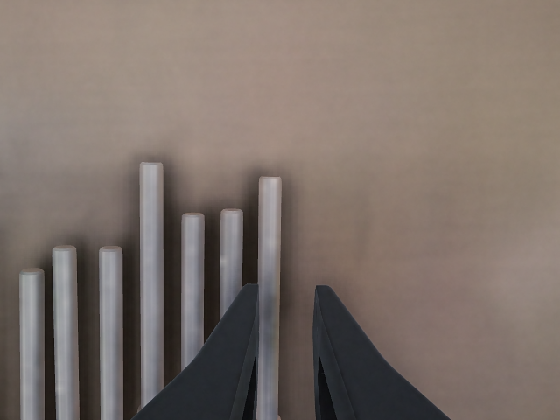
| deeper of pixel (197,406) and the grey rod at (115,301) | grey rod at (115,301) |
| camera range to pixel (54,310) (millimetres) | 115 |
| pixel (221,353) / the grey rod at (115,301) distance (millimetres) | 49 |
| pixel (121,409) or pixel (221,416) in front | pixel (221,416) |
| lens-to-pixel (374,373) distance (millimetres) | 71 |
